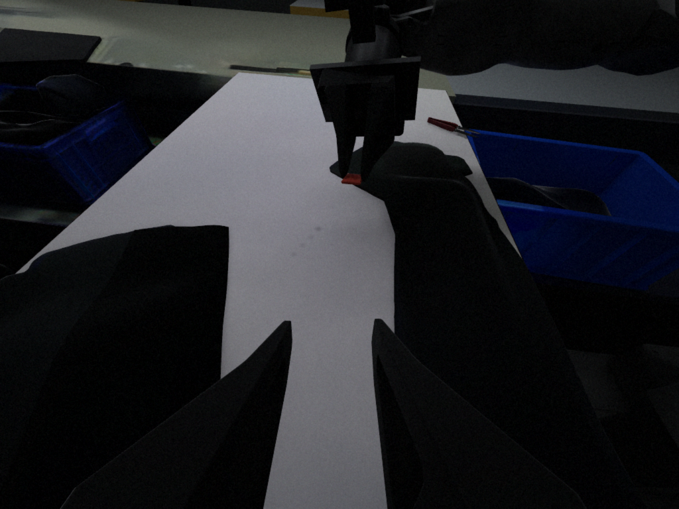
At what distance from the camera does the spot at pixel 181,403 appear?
I'd estimate 18.7 cm.
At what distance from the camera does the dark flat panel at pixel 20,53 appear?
I'd estimate 78.2 cm.
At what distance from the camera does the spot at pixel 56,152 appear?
I'd estimate 62.9 cm.
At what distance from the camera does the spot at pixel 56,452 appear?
I'd estimate 15.8 cm.
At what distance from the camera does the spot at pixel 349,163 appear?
I'd estimate 26.0 cm.
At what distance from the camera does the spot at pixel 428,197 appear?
I'd estimate 33.4 cm.
